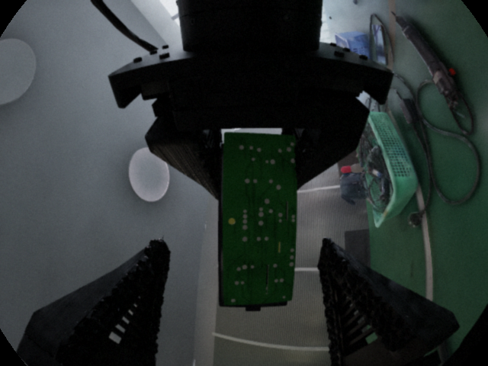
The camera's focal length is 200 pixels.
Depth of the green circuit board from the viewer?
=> 0.091 m
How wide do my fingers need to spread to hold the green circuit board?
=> 0.036 m
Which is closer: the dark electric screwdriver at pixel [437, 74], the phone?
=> the dark electric screwdriver
